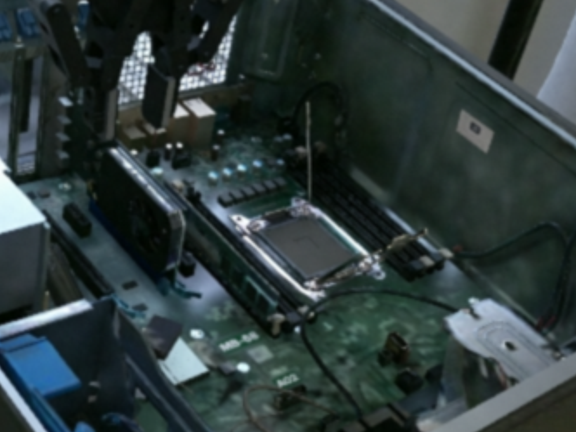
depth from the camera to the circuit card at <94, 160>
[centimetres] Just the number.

71.4

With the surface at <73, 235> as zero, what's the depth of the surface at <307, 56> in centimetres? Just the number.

12.8

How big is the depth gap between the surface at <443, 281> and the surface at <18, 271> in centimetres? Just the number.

25.6

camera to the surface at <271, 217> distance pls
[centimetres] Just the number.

77.2

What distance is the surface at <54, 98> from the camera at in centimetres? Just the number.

72.2

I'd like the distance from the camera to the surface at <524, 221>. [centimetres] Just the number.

71.7

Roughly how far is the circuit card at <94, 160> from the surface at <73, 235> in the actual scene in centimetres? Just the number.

5.2

